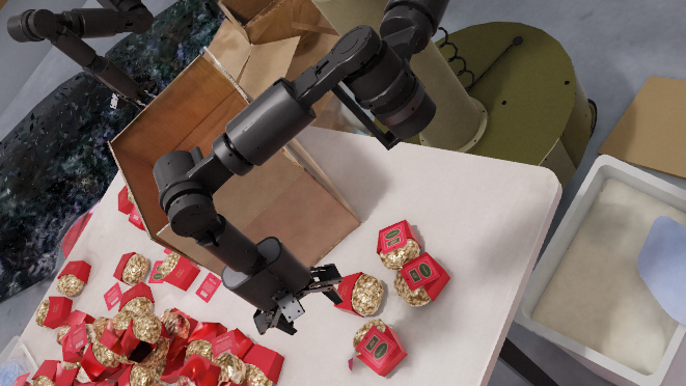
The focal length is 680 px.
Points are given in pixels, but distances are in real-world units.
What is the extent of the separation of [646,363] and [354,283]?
0.54 metres

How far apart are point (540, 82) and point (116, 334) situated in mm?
1169

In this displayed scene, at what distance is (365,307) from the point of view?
3.947 feet

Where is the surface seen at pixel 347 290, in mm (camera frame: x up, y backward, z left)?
(-177, -1242, -7)

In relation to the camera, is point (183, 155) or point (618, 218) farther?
point (618, 218)

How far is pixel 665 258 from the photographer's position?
4.061 feet

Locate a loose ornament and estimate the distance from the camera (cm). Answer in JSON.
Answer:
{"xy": [257, 378], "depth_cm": 124.6}

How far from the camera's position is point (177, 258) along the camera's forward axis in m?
1.52

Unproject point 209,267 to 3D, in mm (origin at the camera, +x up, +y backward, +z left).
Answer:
(-132, -1212, 238)

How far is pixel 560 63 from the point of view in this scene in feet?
5.66

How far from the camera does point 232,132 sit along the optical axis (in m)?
0.80

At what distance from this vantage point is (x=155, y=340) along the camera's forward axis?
4.264 feet

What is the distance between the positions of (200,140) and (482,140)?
0.72m

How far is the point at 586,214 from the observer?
1.42m

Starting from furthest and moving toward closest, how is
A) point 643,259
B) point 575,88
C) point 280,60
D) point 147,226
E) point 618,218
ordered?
1. point 280,60
2. point 575,88
3. point 618,218
4. point 643,259
5. point 147,226

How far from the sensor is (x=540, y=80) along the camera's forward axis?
1.74 metres

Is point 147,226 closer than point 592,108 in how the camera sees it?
Yes
